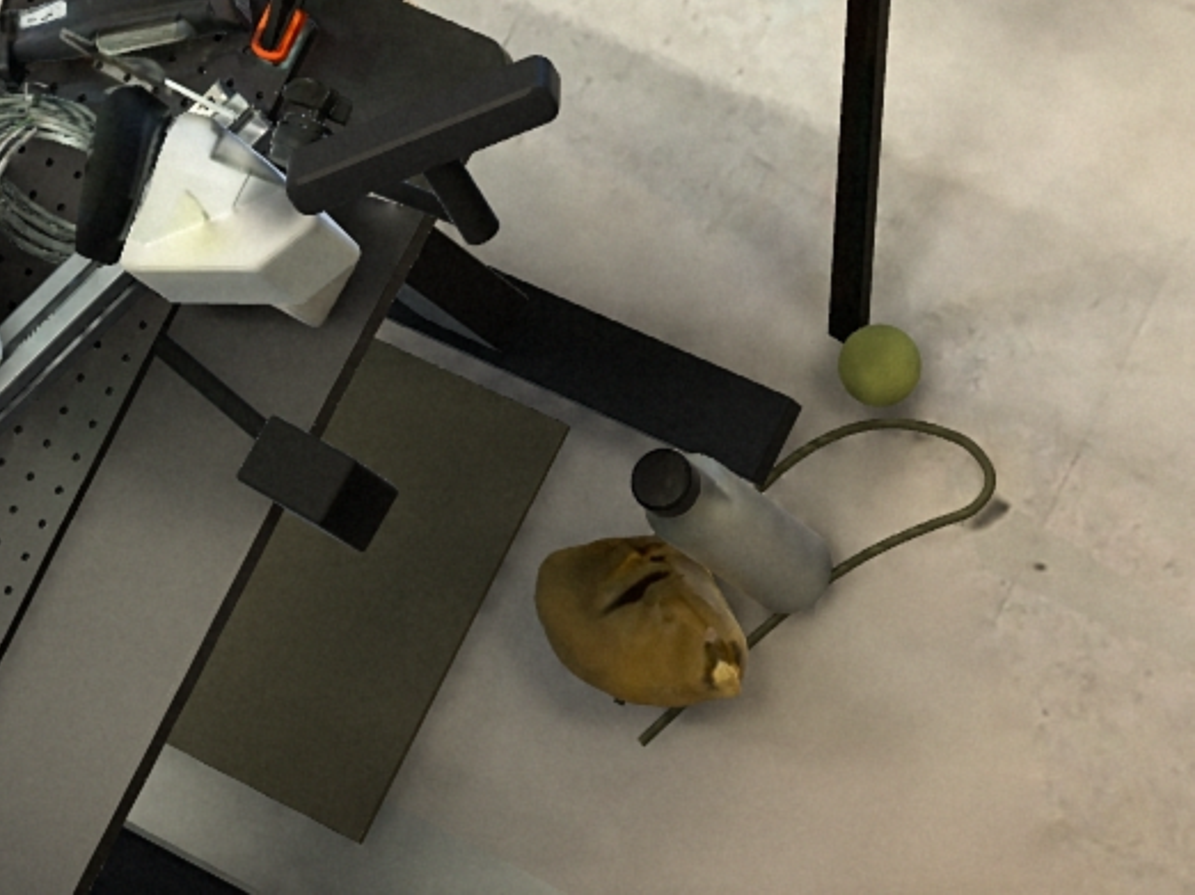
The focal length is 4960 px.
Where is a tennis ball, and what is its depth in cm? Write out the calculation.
Position in the image: (884, 362)
Edge pixels: (849, 395), (908, 336)
Span in pixels = sqrt((908 - 849)**2 + (395 - 336)**2) = 83 px
True span ~ 6.5 cm
Depth = focal length * true span / span in pixels = 4960 * 6.5 / 83 = 388.4 cm
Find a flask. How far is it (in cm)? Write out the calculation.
Position in the image: (745, 532)
Edge pixels: (704, 567), (755, 490)
Span in pixels = sqrt((755 - 704)**2 + (567 - 490)**2) = 92 px
True span ~ 7.0 cm
Depth = focal length * true span / span in pixels = 4960 * 7.0 / 92 = 377.4 cm
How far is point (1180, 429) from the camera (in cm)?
377.8
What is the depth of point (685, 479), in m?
3.623
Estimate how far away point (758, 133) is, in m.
4.008
